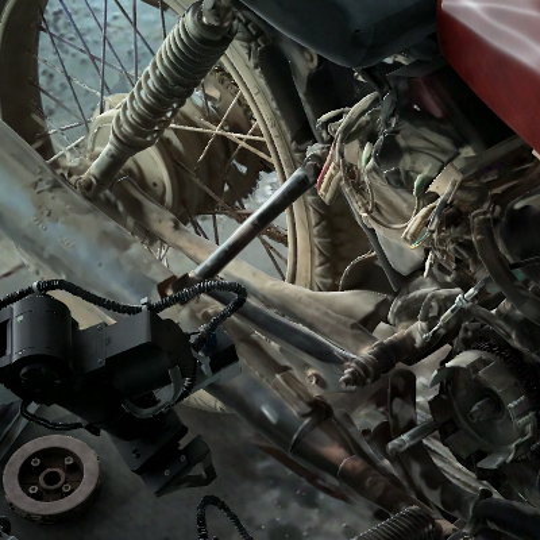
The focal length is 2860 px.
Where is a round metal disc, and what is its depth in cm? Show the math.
Pixel: (57, 501)
Endpoints: (4, 485), (101, 474)
Apparent span = √((101 − 4)² + (485 − 474)²) = 98 px
Physical span ≈ 10.5 cm
Distance from the camera = focal length × physical span / apparent span = 2860 × 10.5 / 98 = 306.4 cm
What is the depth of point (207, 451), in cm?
265.5
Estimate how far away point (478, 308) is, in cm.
267.2
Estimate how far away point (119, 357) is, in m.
2.550
